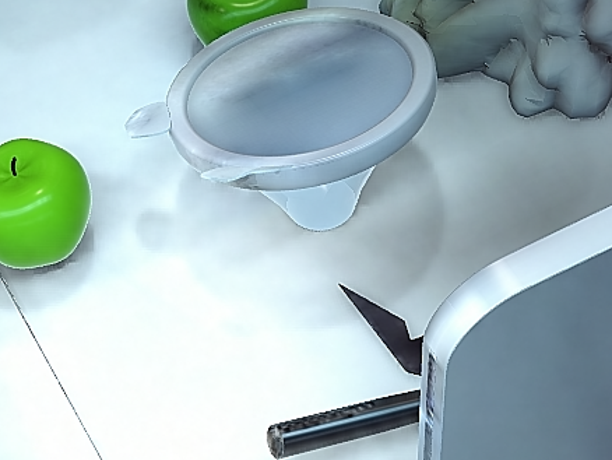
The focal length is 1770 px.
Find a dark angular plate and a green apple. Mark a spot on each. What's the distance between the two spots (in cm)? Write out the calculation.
Dark angular plate: at (404, 353), depth ≈ 105.3 cm
Green apple: at (7, 209), depth ≈ 105.8 cm
Offset in the image plane ≈ 25.2 cm
Depth offset = 105.8 − 105.3 = 0.5 cm
Straight-line distance = √(offset in the image plane² + depth offset²) = √(25.2² + 0.5²) = 25.2 cm
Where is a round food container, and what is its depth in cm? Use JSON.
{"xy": [310, 197], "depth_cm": 106.1}
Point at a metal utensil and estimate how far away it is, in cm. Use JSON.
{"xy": [369, 424], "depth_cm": 95.7}
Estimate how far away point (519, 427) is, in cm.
76.5
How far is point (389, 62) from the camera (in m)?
1.058
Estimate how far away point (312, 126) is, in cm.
102.9
